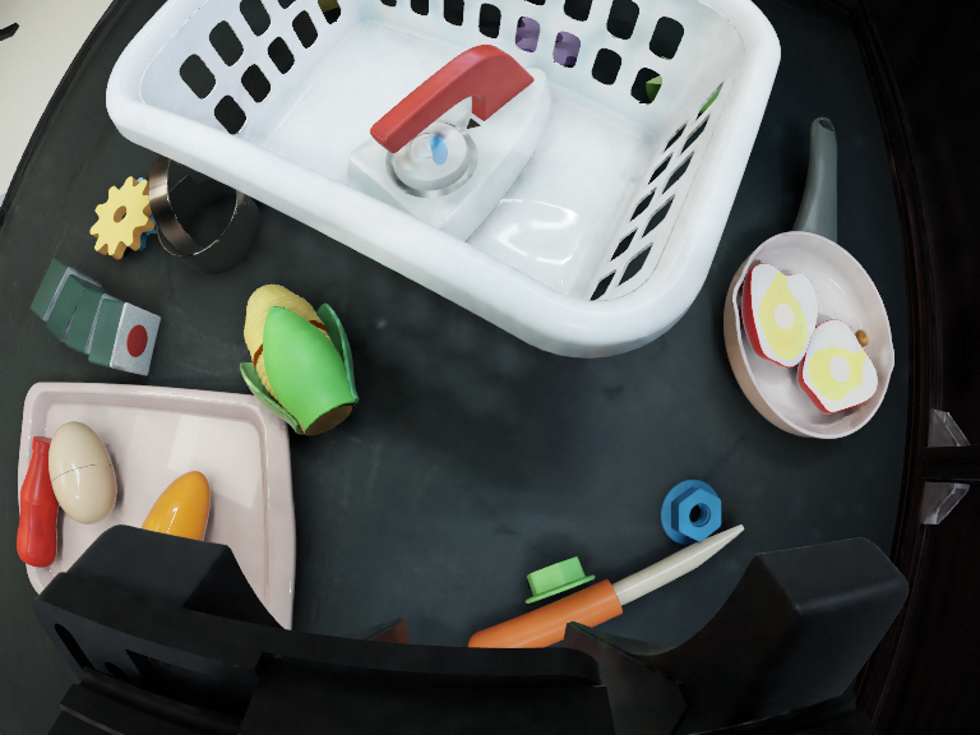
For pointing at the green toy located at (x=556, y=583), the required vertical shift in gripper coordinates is down.
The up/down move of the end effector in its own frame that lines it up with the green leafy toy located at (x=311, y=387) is 5cm up.
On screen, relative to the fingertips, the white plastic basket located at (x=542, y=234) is higher.
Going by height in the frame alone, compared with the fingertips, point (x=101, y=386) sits higher.
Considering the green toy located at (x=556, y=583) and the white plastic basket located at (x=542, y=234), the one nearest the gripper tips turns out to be the green toy.
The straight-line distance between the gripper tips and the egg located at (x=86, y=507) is 23cm.
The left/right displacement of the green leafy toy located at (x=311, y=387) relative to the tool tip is 8cm left.
